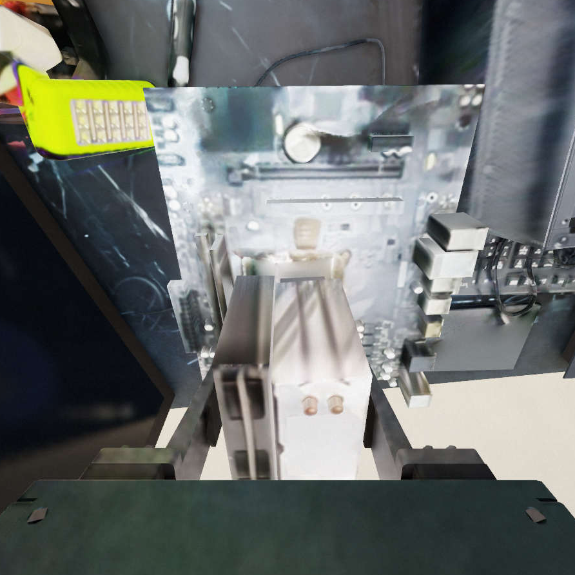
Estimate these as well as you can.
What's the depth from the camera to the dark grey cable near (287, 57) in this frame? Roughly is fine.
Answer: I'd say 0.32 m.
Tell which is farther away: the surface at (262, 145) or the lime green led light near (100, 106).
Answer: The lime green led light near (100, 106), I'd say.
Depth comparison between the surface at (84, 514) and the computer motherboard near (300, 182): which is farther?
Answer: The computer motherboard near (300, 182) is the more distant one.
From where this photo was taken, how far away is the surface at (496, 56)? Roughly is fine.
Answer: Around 0.21 m.
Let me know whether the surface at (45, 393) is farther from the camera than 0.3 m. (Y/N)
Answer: Y.
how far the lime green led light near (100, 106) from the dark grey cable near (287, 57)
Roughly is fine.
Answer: I get 0.19 m.
